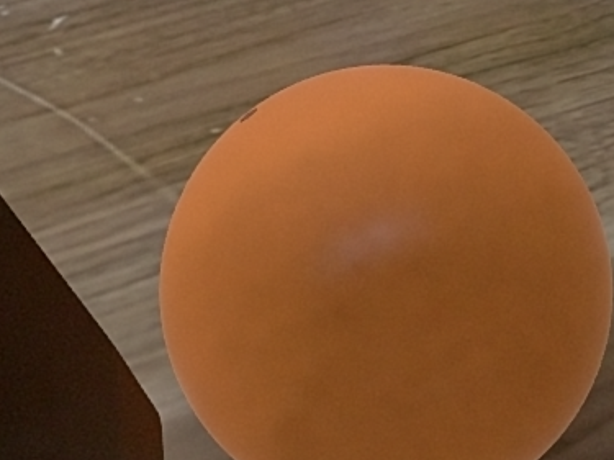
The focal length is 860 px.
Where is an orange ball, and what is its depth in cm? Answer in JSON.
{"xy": [359, 243], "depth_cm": 11.1}
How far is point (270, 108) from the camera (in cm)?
12.8
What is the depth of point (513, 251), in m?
0.115
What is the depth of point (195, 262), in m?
0.122
